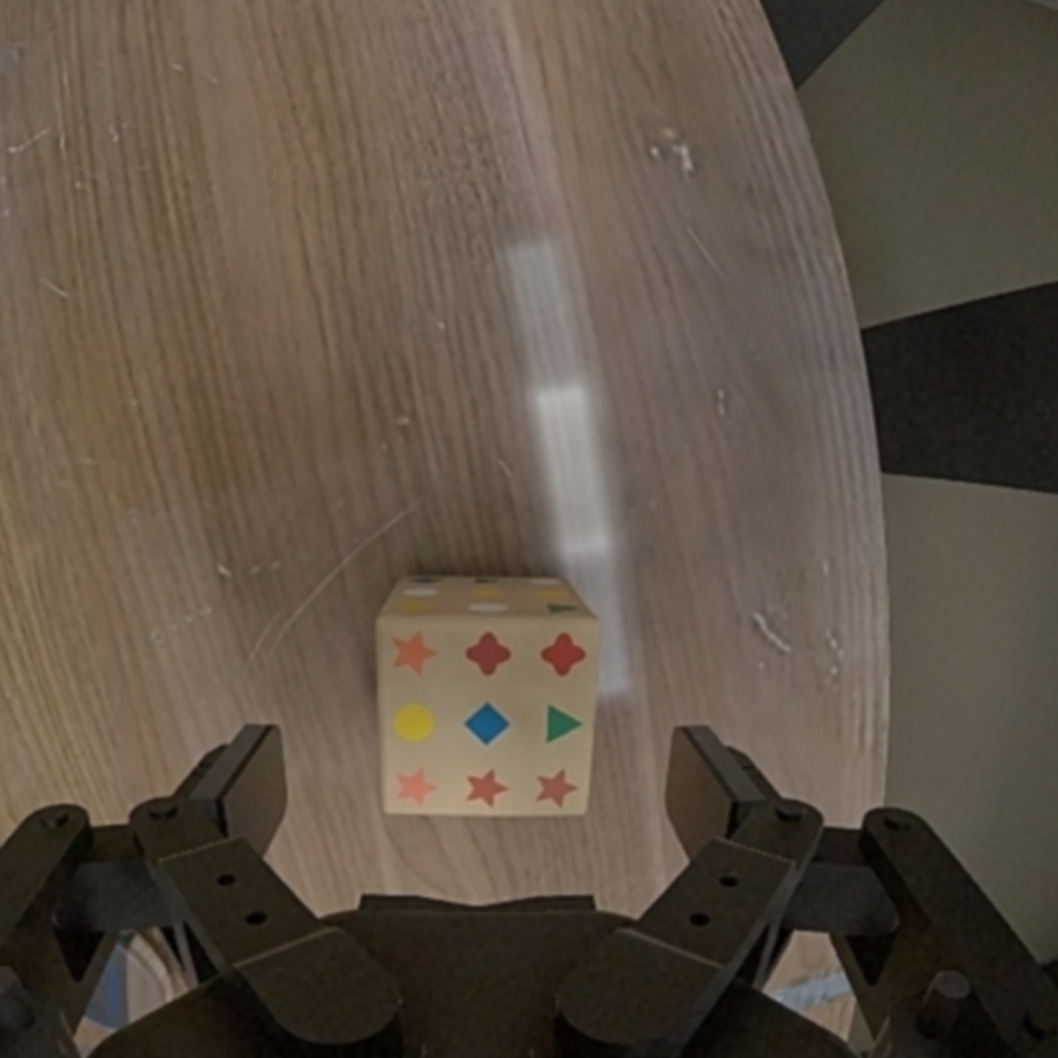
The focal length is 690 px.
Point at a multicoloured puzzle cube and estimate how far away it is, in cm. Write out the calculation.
Pixel: (484, 696)
Endpoints: (377, 696), (595, 696)
Apparent size = 595 - 377 = 218 px
Actual size ≈ 5.7 cm
Distance = focal length × actual size / apparent size = 690 × 5.7 / 218 = 18.0 cm
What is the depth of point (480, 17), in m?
0.178
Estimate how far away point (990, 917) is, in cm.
6.5
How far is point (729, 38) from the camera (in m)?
0.175
